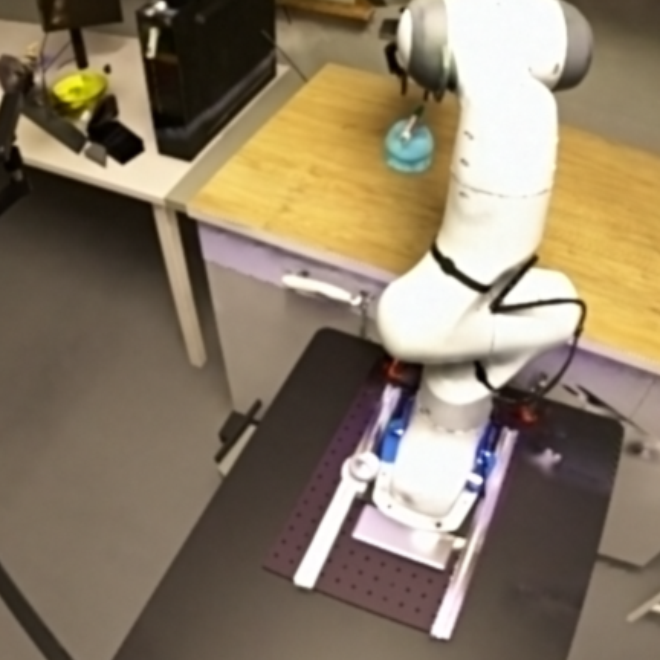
Relative to the camera, pixel (x=382, y=136) is deeper than pixel (x=541, y=469) by 0.32 m.
In camera coordinates, the black box seen at (x=211, y=19) has a depth of 1.39 m.
The distance between the lens and pixel (x=129, y=500) is 1.80 m.
Straight-line distance, the black box seen at (x=211, y=19) to pixel (x=83, y=564): 1.47 m.
The distance between the lens and pixel (x=83, y=564) is 1.67 m.
The camera sees pixel (x=578, y=442) at a depth of 1.09 m.
The depth at pixel (x=590, y=532) is 0.98 m.
Measured in 3D, the distance from pixel (x=382, y=136) to pixel (x=578, y=442) is 0.77 m.
